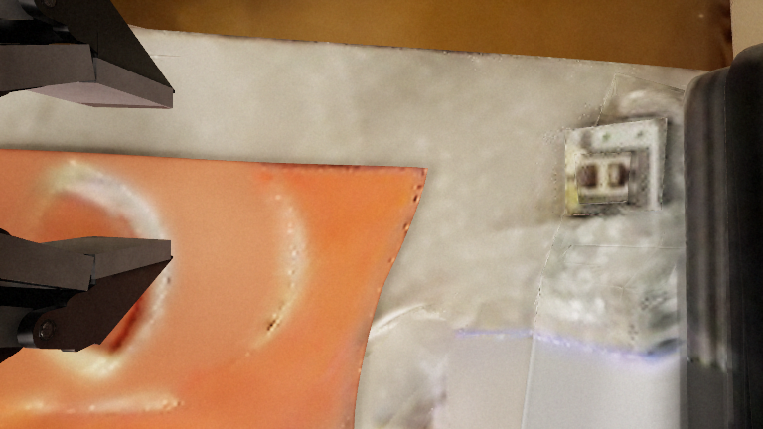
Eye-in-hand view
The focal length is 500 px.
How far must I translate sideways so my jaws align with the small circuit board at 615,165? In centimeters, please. Right by 17.9cm.
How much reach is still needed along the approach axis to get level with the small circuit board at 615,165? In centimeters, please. 8.4cm.
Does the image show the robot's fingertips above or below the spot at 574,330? Above.
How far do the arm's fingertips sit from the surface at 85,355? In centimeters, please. 8.9cm.
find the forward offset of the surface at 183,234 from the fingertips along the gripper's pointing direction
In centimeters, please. 4.5cm.
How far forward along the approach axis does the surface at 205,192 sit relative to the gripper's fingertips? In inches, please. 1.9in.
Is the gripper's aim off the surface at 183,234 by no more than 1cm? No.
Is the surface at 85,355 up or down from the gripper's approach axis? Down.
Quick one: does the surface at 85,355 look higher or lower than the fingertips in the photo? Lower.
